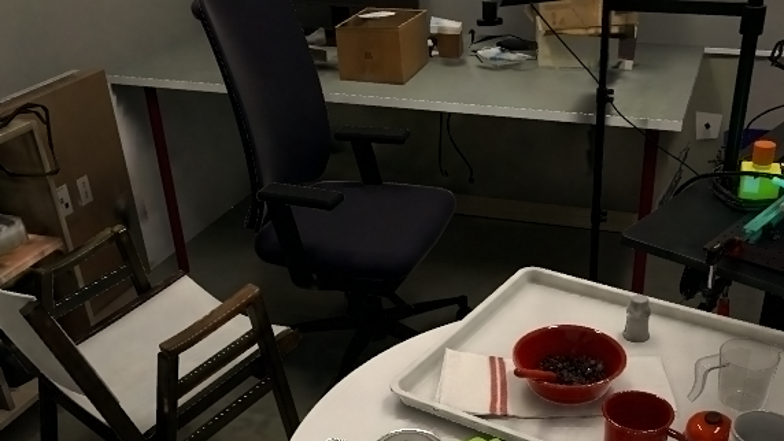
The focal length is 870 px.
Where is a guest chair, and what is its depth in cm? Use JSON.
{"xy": [139, 399], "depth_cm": 194.3}
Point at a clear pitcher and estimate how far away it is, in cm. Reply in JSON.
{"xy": [751, 364], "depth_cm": 125.1}
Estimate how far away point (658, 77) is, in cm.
266.5
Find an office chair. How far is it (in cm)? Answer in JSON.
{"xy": [266, 96], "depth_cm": 236.6}
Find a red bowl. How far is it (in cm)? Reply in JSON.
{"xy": [542, 344], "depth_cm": 132.6}
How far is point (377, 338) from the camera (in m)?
2.611
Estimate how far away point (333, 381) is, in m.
2.428
